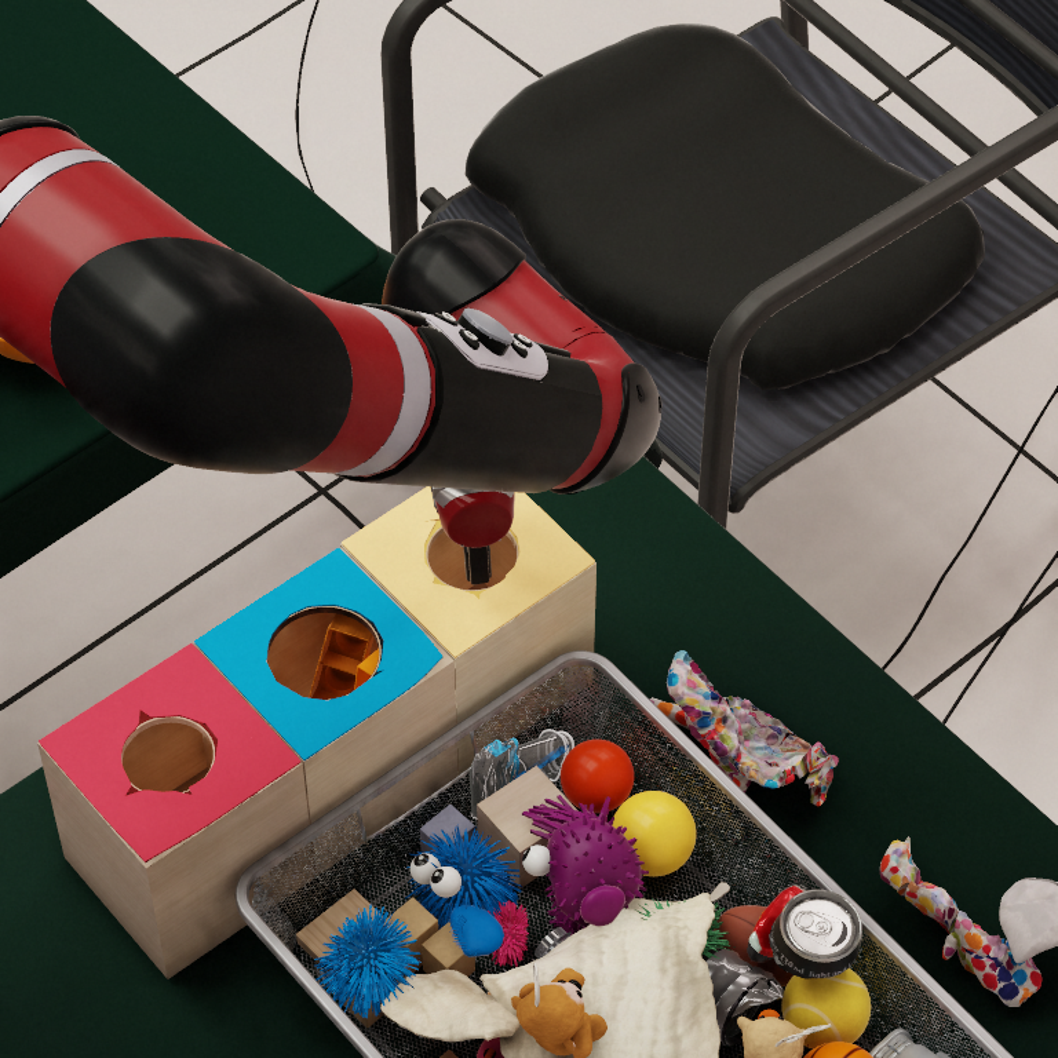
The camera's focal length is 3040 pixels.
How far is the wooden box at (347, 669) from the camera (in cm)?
215.0
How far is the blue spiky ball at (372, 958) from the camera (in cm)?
203.7
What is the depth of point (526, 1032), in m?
1.991
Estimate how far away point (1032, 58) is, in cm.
283.2
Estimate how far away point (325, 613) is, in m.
2.165
